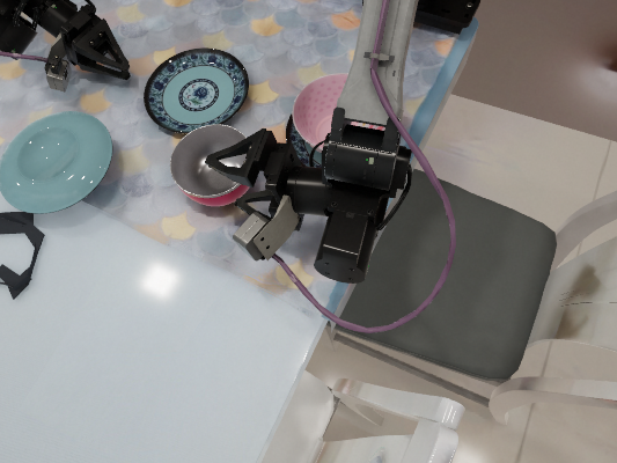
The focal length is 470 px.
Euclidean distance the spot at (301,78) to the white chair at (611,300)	609 millimetres
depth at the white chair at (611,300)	719 millimetres
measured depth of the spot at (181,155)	713 millimetres
